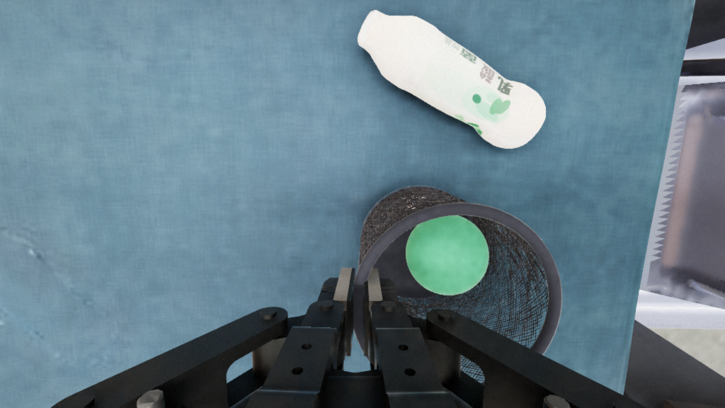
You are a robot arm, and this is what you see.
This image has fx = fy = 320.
**Question:** Tell me the distance from the camera to the black mesh cup at <386, 228>. Answer in inches. No need to be exact.
**Answer:** I'd estimate 6 inches.

**Question:** From the camera, how far is the white bottle at <469, 80>, in inches? No need to be exact.
**Answer:** Estimated at 7 inches.

**Question:** Answer this for the image: the surface at <439, 358> closer to the camera than the surface at <112, 168>?
**Answer:** yes

**Question:** How much is the distance from the surface at <112, 168> to the black mesh cup at <386, 228>, in inches? No need to be exact.
**Answer:** 8 inches or so.

